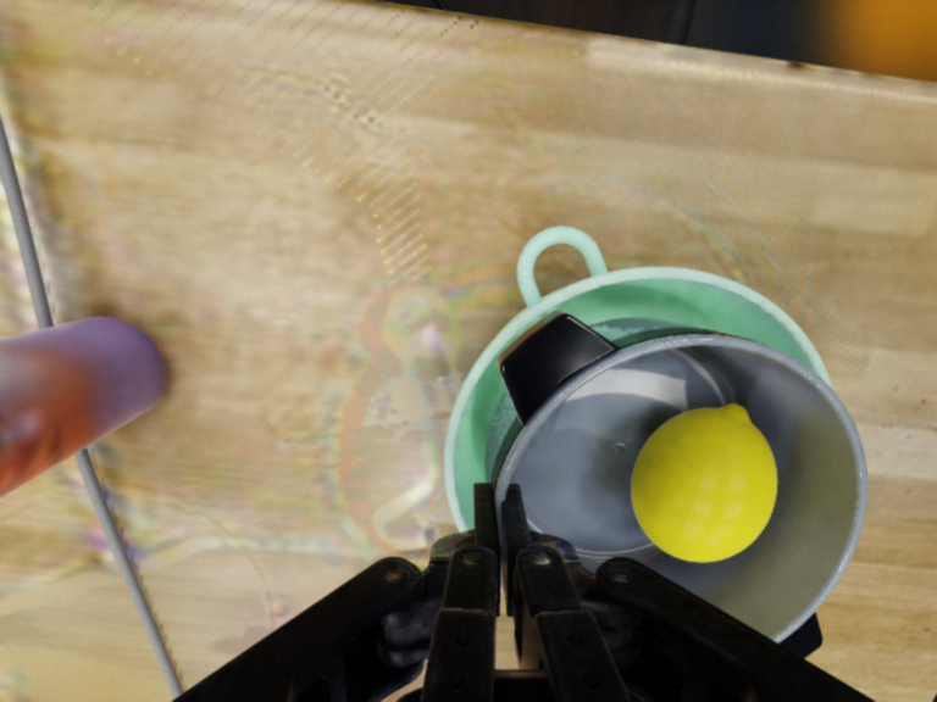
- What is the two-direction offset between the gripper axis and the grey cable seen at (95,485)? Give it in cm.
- left: 19.8 centimeters, down: 3.2 centimeters
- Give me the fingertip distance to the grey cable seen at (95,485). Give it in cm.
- 21.4 centimeters
